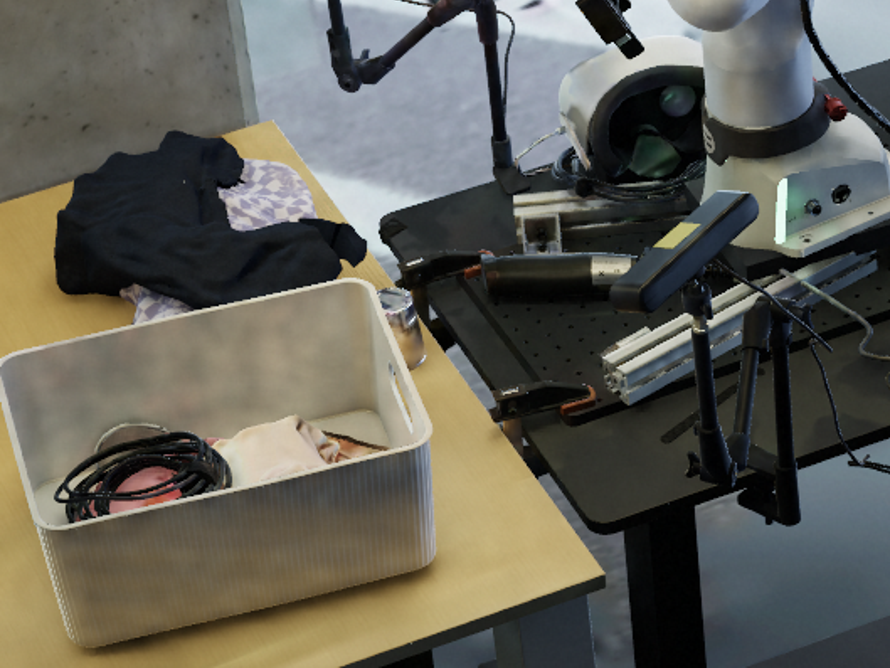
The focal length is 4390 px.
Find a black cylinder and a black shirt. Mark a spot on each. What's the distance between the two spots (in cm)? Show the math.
Black cylinder: at (561, 271), depth ≈ 455.3 cm
Black shirt: at (164, 206), depth ≈ 461.8 cm
Offset across the image ≈ 42.4 cm
Depth offset = 461.8 - 455.3 = 6.5 cm
Total distance = sqrt(offset across the image^2 + depth offset^2) = sqrt(42.4^2 + 6.5^2) = 42.9 cm
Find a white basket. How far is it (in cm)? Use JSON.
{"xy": [295, 527], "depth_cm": 415.7}
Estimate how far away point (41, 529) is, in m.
4.095
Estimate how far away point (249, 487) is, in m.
4.109
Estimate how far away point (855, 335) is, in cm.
450.6
